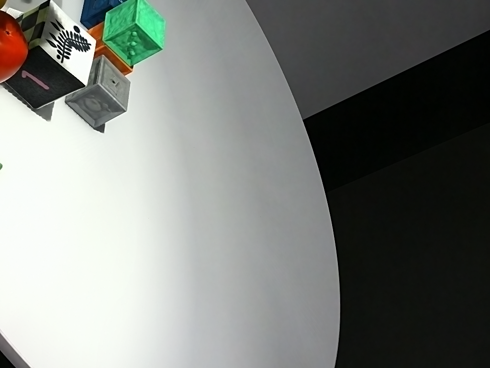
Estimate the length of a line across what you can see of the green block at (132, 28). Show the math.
True span ≈ 7.5 cm
Edges: (119, 4), (148, 57)
Apparent span = √((148 − 119)² + (57 − 4)²) = 60 px
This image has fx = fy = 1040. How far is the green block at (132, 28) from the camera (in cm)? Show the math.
Depth = focal length × true span / apparent span = 1040 × 7.5 / 60 = 130.0 cm
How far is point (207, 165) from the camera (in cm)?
149.6
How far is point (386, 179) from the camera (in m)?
2.20
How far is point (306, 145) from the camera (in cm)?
184.0
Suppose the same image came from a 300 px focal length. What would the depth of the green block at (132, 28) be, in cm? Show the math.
Depth = focal length × true span / apparent span = 300 × 7.5 / 60 = 37.5 cm
